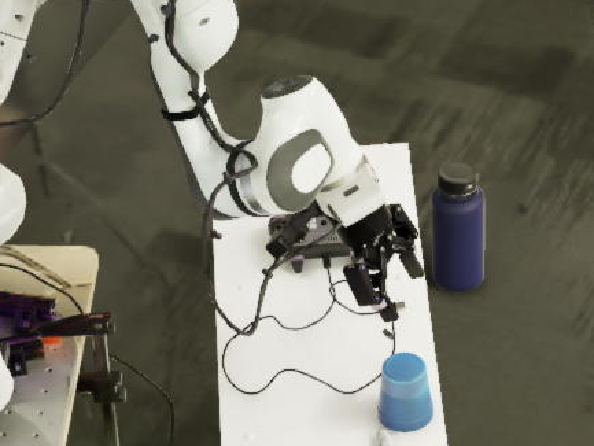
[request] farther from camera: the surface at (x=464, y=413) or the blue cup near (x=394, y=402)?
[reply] the surface at (x=464, y=413)
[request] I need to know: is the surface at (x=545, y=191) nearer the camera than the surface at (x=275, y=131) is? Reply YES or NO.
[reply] NO
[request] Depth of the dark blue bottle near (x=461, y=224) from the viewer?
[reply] about 456 cm
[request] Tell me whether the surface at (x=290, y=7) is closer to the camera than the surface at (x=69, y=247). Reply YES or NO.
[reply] NO
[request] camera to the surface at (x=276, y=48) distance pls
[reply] about 524 cm
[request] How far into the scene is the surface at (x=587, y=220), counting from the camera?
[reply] about 480 cm
